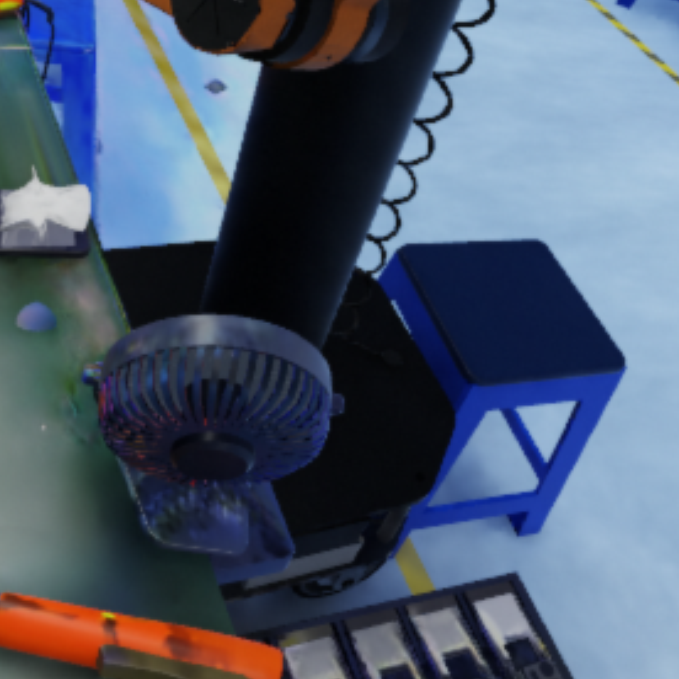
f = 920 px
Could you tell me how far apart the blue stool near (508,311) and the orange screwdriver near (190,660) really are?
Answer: ~91.3cm
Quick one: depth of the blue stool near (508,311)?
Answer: ~135.7cm
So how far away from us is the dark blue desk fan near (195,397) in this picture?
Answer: ~51.7cm
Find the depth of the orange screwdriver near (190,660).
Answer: ~53.7cm
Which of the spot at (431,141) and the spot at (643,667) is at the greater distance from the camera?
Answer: The spot at (643,667)
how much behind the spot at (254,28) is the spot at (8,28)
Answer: ~56.0cm
